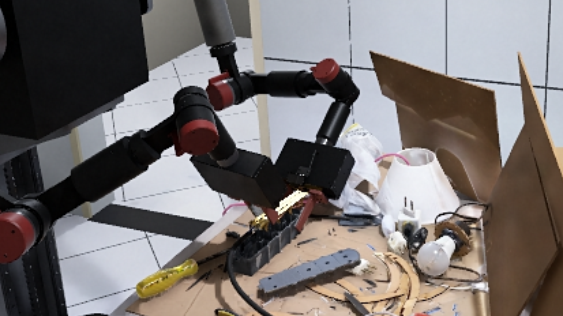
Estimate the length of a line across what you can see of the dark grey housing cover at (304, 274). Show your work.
Physical size ≈ 17.4 cm
Edge pixels: (263, 290), (359, 253)
Size in pixels = √((359 - 263)² + (290 - 253)²) = 103 px
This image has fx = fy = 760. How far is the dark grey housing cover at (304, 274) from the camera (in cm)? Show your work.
Distance from the camera = focal length × physical size / size in pixels = 760 × 17.4 / 103 = 128.4 cm
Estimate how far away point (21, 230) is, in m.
1.004
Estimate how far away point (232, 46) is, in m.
1.655
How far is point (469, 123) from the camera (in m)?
1.426
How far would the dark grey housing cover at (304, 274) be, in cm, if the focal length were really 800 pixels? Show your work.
Distance from the camera = focal length × physical size / size in pixels = 800 × 17.4 / 103 = 135.1 cm
